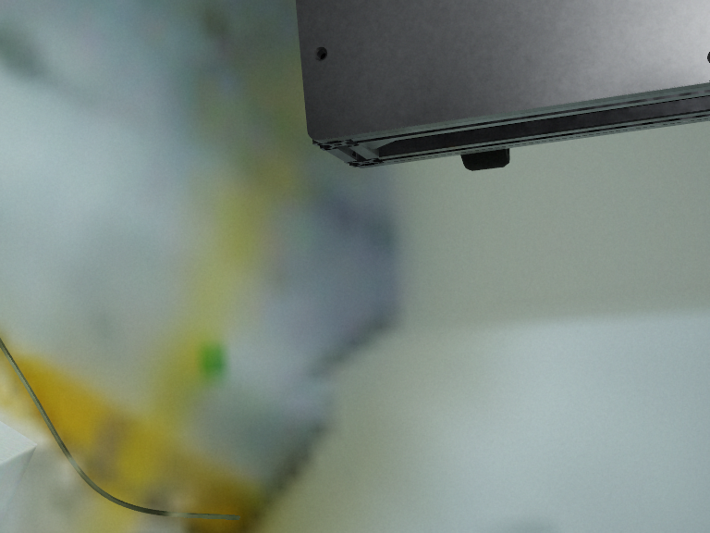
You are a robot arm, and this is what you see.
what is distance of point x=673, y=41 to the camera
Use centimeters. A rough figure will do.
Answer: 50 centimeters
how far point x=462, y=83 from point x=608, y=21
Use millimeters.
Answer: 99 millimeters
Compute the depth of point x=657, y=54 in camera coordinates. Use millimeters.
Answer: 505 millimeters
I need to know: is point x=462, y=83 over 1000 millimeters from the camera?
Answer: nope
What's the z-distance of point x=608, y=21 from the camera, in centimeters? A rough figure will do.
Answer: 51 centimeters
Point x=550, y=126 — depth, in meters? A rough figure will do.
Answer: 0.61 meters
